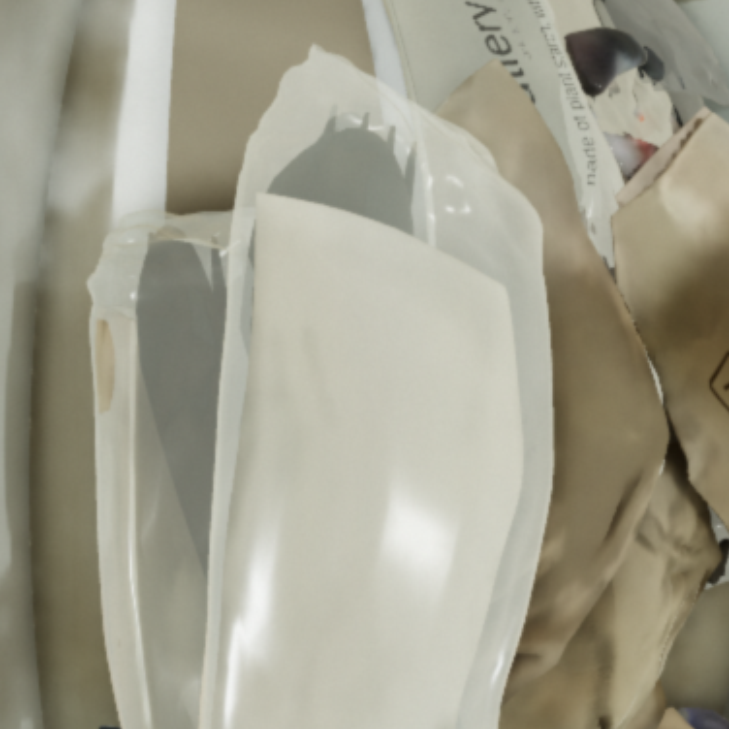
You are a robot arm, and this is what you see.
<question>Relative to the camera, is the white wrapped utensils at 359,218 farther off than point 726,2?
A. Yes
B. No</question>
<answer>B. No</answer>
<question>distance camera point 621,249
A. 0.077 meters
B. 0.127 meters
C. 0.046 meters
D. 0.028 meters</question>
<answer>B. 0.127 meters</answer>
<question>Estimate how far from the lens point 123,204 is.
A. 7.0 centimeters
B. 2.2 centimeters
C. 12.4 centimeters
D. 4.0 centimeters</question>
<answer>C. 12.4 centimeters</answer>
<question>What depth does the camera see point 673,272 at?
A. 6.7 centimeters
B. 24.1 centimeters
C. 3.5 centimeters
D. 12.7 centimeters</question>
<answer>D. 12.7 centimeters</answer>
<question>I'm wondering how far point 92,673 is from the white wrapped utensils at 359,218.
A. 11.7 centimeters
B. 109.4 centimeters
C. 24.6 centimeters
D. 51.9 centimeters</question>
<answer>A. 11.7 centimeters</answer>
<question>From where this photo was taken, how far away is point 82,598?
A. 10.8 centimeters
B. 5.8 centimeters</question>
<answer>A. 10.8 centimeters</answer>
